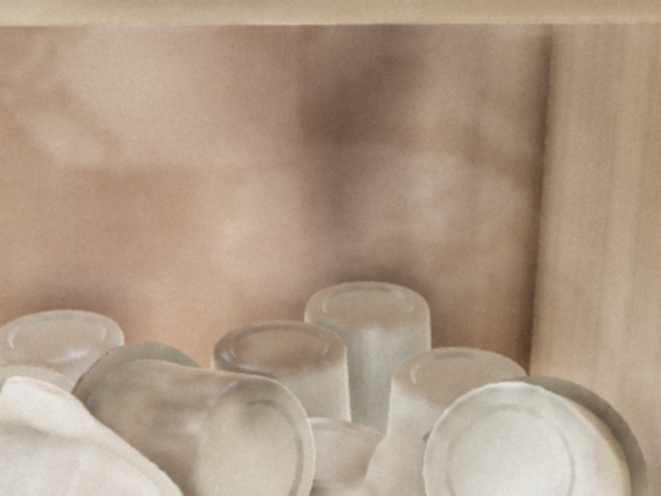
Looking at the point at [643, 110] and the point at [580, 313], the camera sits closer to the point at [643, 110].
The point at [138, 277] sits 30.2 cm from the camera.
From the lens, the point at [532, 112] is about 29.3 cm away.
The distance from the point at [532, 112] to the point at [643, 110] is 7.0 cm.
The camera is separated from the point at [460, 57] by 28.8 cm.
